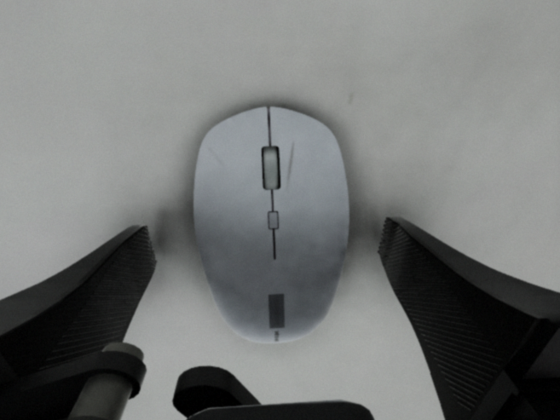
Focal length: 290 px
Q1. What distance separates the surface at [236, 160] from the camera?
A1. 10.6 centimeters

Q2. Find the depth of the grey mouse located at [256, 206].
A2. 10.3 centimeters

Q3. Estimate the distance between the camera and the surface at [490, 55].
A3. 12.0 centimeters

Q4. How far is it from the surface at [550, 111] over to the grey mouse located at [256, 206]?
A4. 13.7 centimeters

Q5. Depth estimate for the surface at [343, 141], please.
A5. 12.6 centimeters

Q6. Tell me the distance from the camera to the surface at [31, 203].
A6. 12.6 centimeters

